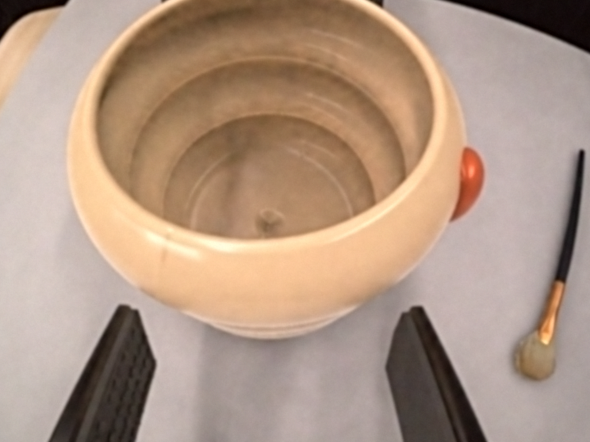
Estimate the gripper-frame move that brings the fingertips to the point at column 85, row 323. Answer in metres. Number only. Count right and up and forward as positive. -0.090, -0.040, +0.040
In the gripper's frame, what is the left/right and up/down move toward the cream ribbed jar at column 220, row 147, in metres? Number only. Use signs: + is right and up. -0.026, +0.023
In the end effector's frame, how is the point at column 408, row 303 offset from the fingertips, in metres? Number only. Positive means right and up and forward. +0.062, -0.033, +0.050
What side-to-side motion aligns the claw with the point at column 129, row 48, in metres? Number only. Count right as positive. -0.044
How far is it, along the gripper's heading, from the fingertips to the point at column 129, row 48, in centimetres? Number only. 4.4
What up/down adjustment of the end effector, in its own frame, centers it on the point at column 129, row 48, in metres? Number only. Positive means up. +0.076
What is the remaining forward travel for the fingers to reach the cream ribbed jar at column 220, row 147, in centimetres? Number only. 10.3
